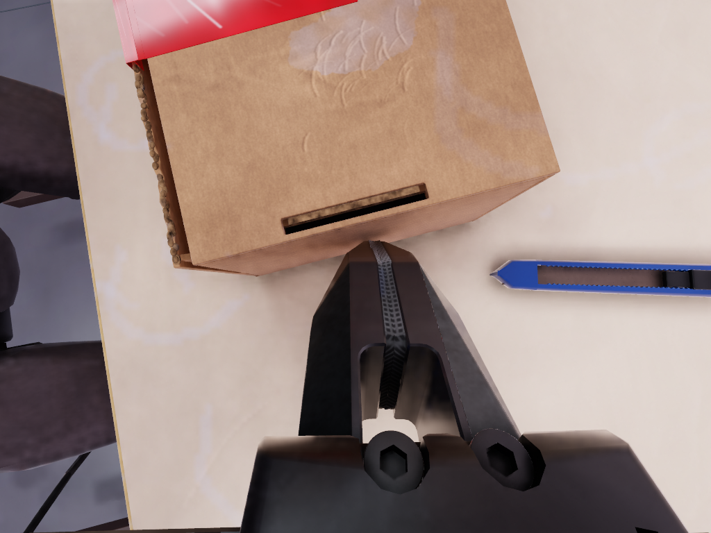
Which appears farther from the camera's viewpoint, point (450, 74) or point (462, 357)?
point (450, 74)

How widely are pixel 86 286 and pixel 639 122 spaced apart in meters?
1.217

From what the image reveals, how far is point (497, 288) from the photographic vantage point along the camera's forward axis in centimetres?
13.1

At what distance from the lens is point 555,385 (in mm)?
127

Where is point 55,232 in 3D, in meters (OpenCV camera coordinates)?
(-0.911, -0.104, 0.925)

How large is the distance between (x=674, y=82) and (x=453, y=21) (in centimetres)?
13.7

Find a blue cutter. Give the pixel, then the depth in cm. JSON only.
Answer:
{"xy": [612, 279], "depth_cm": 12.6}

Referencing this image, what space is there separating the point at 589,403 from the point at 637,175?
0.335 feet

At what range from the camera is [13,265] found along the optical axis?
0.838 ft

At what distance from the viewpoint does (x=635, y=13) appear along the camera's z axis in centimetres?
14.3

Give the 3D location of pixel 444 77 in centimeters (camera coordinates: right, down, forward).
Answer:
(2.3, -4.9, 7.8)

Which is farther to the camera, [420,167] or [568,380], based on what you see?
[568,380]

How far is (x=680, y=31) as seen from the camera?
5.60 inches

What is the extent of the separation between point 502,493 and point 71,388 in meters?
0.336

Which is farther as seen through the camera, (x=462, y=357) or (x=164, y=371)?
(x=164, y=371)

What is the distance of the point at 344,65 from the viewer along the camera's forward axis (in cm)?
7.8

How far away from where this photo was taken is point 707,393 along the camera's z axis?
0.127 metres

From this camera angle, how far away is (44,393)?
0.763ft
